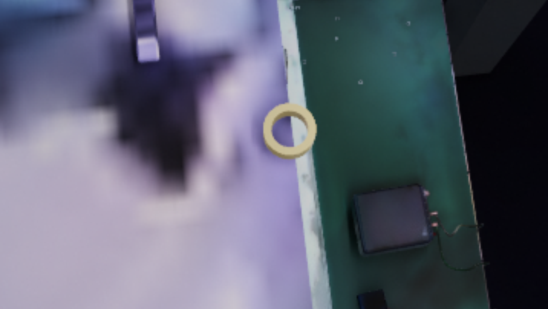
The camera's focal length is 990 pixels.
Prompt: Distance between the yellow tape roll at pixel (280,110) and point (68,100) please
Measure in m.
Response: Just about 0.31 m.

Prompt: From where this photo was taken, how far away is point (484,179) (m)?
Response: 2.65 m from the camera.

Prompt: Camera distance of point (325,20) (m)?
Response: It's 1.96 m away.

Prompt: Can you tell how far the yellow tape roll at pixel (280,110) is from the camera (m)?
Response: Maybe 1.41 m.

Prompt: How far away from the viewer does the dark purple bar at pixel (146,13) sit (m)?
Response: 1.46 m, roughly.

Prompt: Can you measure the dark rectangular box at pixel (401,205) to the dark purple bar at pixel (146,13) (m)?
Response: ~0.62 m

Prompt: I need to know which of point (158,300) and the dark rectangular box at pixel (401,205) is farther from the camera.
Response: Looks like the dark rectangular box at pixel (401,205).

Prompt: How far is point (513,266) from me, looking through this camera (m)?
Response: Somewhere near 2.61 m.

